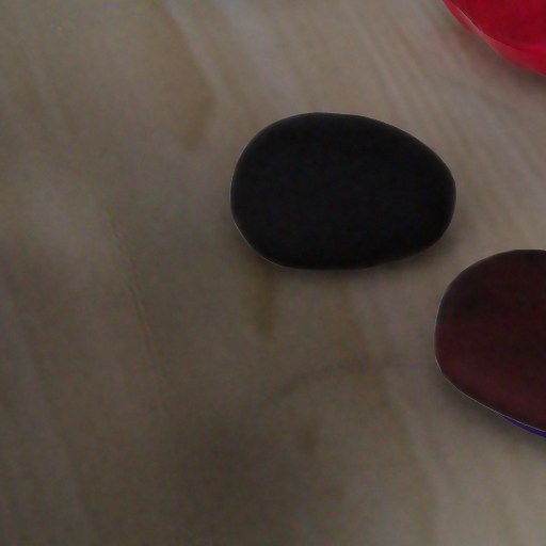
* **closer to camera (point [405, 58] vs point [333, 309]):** Point [333, 309]
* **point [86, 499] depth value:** 455 mm
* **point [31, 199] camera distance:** 553 mm
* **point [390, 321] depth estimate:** 520 mm
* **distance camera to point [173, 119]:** 594 mm
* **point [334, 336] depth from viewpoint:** 513 mm
